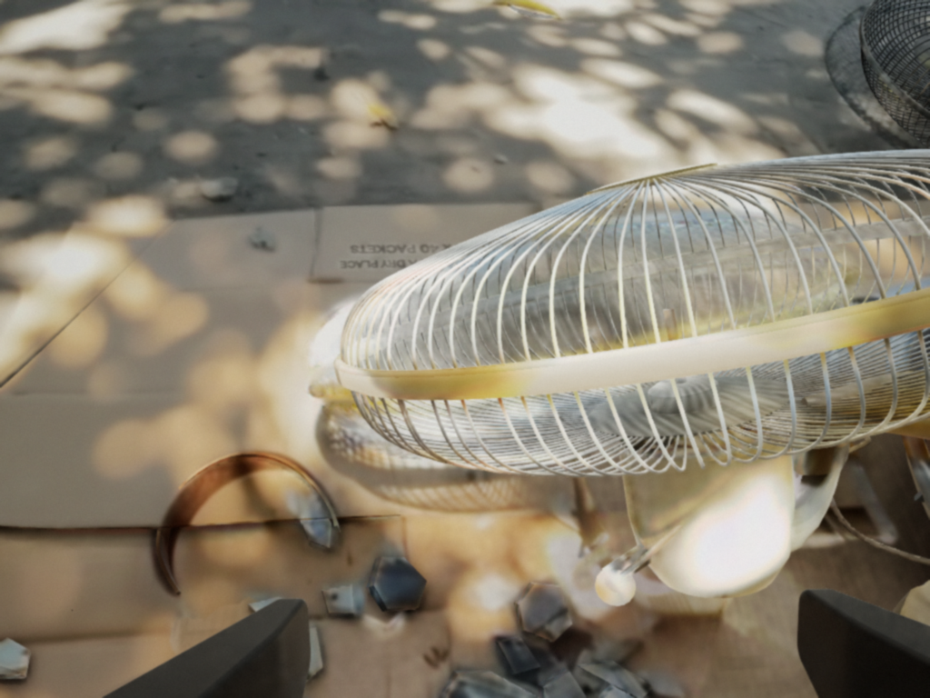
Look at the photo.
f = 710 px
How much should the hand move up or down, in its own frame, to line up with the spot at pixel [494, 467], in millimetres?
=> The TCP, moving up or down in the gripper's own frame to center on the spot at pixel [494, 467], needs to go 62 millimetres down.
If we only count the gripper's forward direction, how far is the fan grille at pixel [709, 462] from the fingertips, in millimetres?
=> 355 millimetres from the fingertips.
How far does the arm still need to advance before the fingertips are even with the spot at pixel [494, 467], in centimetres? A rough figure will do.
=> Roughly 27 centimetres.
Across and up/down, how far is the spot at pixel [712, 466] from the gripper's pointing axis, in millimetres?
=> In the end effector's frame, pointing the fingers straight at the spot at pixel [712, 466] calls for a shift of 144 millimetres to the right and 88 millimetres down.
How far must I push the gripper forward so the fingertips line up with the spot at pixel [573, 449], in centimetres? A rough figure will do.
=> Approx. 22 centimetres.
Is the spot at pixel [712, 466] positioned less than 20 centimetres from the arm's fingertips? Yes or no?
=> No.
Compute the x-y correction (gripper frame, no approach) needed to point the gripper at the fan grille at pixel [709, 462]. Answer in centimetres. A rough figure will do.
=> Shift 14 centimetres to the right and 9 centimetres down.
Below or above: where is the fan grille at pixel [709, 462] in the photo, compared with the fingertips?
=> In the photo, the fan grille at pixel [709, 462] is above the fingertips.
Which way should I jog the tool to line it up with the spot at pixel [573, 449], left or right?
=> Right, no doubt.
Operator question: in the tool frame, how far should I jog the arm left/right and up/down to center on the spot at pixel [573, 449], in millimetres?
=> Aligning the claw with the spot at pixel [573, 449] in the gripper's frame takes 34 millimetres to the right and 38 millimetres down.
